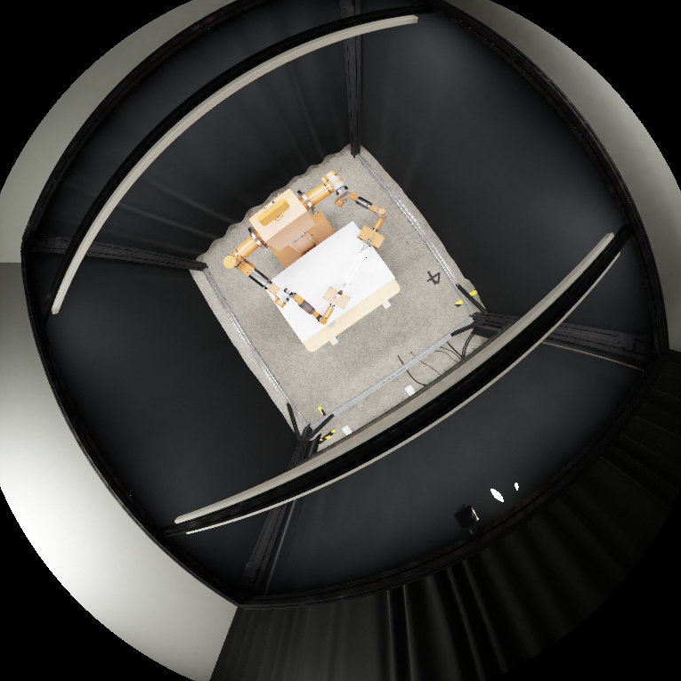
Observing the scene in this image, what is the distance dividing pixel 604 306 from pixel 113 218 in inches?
108.67

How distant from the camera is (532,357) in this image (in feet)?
4.08

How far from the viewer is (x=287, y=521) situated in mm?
1341

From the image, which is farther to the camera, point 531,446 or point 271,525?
point 271,525

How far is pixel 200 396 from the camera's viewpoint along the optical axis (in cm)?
158.5

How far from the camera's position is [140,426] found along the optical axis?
39.09 inches

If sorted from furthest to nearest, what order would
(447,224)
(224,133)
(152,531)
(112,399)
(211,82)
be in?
(447,224), (224,133), (112,399), (152,531), (211,82)

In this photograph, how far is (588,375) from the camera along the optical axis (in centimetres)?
78.1

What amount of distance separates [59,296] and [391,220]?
8.479 feet

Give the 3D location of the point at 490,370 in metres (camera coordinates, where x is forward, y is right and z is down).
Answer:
(0.464, 0.311, 0.063)

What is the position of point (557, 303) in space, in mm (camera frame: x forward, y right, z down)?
(441, 506, -87)

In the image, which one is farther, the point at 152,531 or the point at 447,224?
the point at 447,224

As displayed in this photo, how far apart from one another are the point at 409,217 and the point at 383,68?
58.16 inches

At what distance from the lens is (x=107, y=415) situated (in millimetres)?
830

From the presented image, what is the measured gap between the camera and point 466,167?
1.10m

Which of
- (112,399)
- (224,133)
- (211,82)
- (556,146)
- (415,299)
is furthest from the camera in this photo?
(415,299)

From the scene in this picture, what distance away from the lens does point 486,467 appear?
0.86m

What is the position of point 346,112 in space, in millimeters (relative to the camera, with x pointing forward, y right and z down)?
(1528, 51, -1890)

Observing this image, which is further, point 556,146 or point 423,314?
point 423,314

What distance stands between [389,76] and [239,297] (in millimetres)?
2374

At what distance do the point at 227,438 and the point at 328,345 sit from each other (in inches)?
52.19

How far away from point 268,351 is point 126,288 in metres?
1.53

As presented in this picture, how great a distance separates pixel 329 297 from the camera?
1.63 meters
